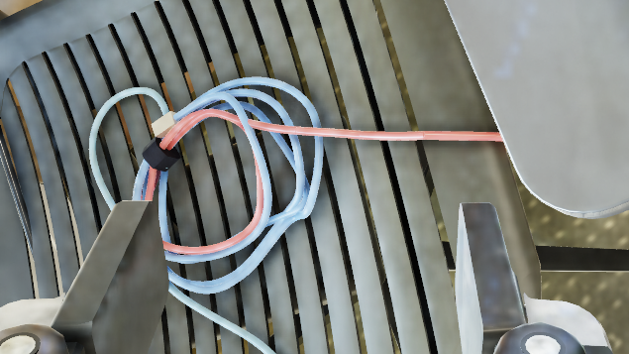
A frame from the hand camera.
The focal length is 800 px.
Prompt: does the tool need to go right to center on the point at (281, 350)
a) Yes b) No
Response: b)

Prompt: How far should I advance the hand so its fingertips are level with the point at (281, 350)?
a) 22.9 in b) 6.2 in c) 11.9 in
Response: c)

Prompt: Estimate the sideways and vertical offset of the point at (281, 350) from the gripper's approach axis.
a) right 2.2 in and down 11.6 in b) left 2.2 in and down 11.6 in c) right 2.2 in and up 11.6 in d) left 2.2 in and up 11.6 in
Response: b)

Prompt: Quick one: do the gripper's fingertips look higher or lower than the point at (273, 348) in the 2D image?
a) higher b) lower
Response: a)

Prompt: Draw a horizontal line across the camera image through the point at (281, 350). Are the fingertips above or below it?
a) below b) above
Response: b)

